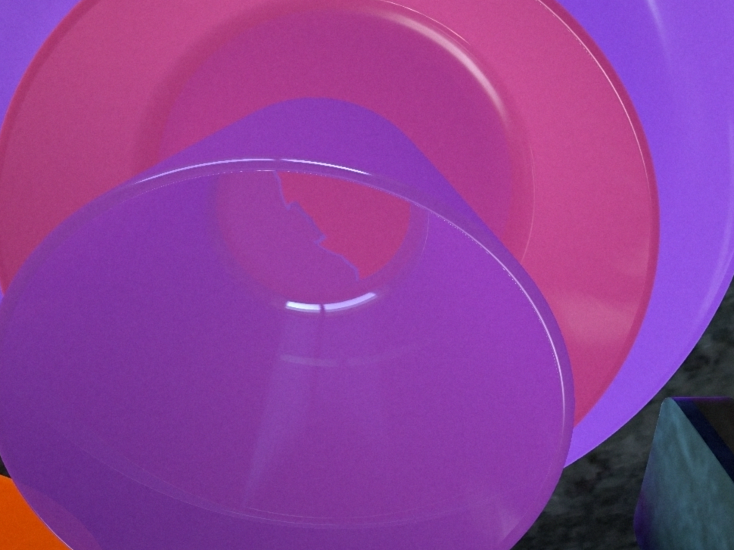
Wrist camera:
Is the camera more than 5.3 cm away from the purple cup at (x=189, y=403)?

Yes

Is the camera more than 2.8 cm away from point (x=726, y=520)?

Yes

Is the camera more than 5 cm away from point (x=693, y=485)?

Yes

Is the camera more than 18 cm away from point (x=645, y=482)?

No

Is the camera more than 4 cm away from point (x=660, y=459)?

Yes

